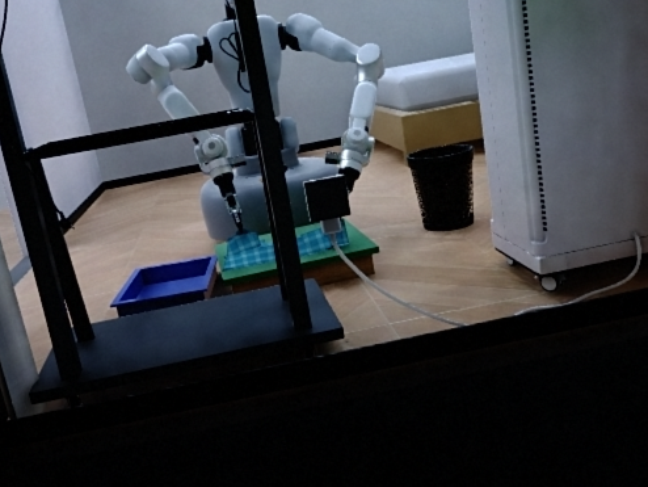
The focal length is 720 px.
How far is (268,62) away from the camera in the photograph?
260.5 cm

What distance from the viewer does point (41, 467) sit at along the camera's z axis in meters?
1.39

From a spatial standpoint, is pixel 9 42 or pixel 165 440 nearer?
pixel 165 440

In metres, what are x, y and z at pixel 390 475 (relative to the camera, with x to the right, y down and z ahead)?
(0.108, 0.381, 1.187)

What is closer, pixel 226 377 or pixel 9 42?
pixel 226 377

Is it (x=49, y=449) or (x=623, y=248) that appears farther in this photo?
(x=623, y=248)

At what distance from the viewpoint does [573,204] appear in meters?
1.77

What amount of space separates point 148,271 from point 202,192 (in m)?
0.41

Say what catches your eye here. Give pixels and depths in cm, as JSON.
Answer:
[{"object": "black stand", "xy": [139, 359], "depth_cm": 160.7}, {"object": "black trash bin", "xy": [437, 176], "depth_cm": 247.7}]

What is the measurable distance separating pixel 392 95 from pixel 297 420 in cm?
285.6

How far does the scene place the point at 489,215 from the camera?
8.676ft

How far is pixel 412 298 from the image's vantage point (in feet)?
6.42

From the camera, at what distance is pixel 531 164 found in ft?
5.73

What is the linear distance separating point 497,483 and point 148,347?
88.0 cm

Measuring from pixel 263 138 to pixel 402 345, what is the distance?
53.7 centimetres

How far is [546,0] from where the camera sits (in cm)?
164.4

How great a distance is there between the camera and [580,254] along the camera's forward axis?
1.81 metres

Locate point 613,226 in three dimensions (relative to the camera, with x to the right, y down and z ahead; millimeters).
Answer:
(715, -43, 1803)
